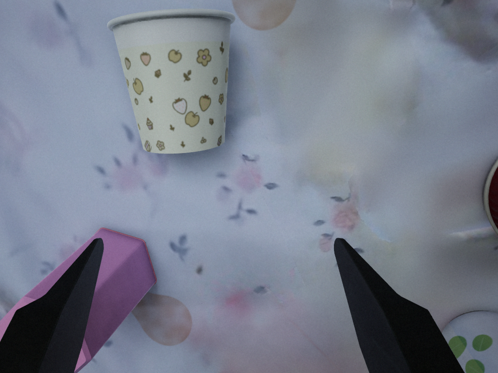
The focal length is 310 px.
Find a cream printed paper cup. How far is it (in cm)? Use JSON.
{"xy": [168, 61], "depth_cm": 15.7}
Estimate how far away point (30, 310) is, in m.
0.084
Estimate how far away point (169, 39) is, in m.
0.152
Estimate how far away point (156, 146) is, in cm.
18.2
